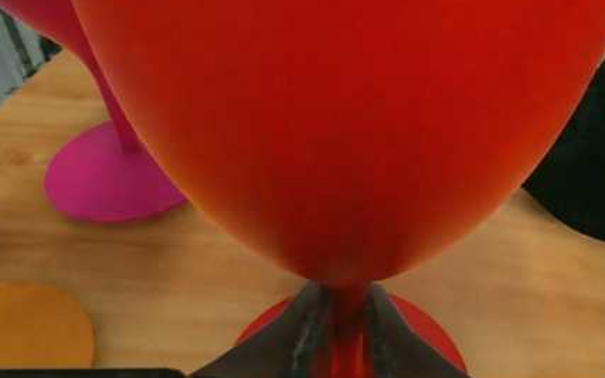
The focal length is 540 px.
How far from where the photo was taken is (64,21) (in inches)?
7.12

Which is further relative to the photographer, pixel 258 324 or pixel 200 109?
pixel 258 324

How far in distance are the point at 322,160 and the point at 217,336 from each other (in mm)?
137

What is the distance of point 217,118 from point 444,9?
0.086 ft

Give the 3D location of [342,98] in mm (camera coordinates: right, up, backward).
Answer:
(4, 9, -53)

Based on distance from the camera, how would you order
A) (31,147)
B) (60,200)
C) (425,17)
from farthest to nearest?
(31,147) > (60,200) > (425,17)

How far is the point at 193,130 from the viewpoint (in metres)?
0.063

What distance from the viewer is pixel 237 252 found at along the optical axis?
0.209m

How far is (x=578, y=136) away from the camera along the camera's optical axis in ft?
0.609

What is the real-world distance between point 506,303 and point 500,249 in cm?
2.5

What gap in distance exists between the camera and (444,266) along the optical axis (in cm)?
19.7

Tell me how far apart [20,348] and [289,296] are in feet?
0.277

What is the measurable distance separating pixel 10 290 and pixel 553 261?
0.194m

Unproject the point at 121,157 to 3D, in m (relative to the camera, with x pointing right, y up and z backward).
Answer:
(-0.078, 0.014, -0.243)

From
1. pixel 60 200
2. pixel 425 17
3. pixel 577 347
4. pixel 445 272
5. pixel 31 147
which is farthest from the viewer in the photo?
pixel 31 147

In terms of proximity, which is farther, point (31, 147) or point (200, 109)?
point (31, 147)

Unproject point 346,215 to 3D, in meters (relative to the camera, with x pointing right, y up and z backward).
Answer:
(0.006, -0.003, -0.067)

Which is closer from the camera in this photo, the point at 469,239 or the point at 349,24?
the point at 349,24

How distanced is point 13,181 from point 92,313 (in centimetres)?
9.0

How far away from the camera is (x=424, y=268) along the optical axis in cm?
19.7

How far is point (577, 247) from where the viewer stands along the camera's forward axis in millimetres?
200

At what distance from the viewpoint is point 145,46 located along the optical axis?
0.057 m

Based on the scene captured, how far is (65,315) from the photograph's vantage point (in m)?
0.189
